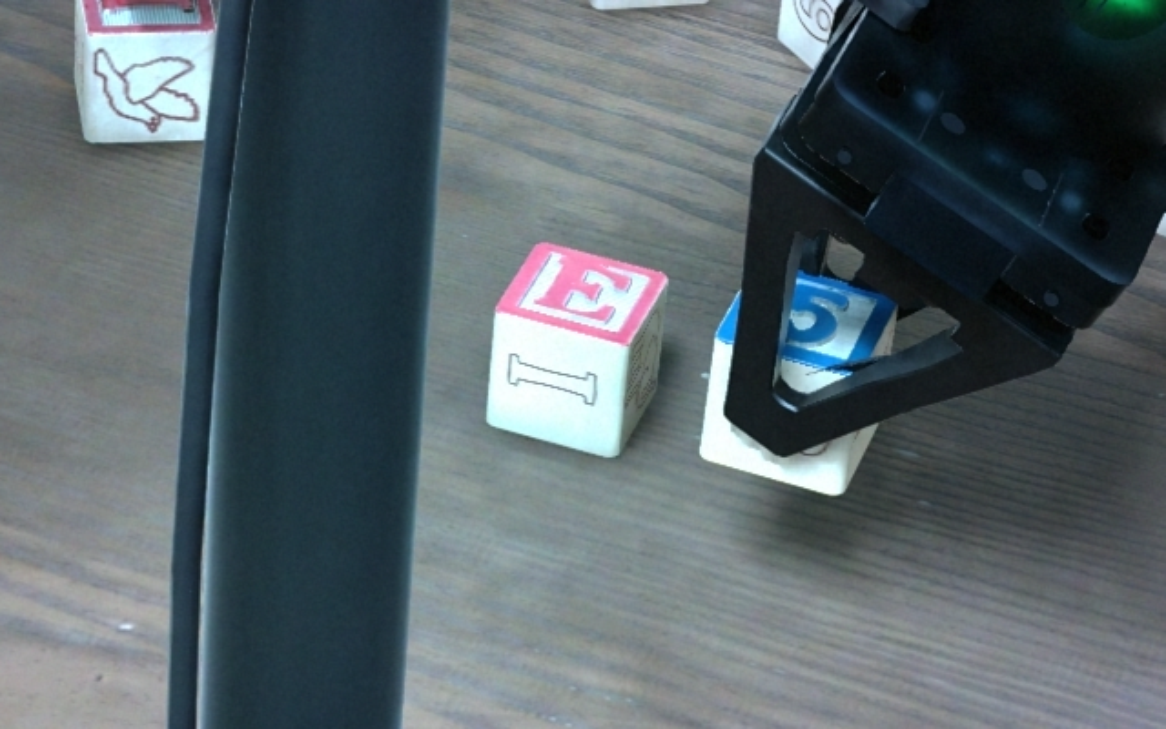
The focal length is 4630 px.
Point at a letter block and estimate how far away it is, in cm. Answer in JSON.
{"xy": [583, 336], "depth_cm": 96.6}
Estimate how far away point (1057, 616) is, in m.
0.95
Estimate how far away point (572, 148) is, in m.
1.08
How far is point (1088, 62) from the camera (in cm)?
82.6
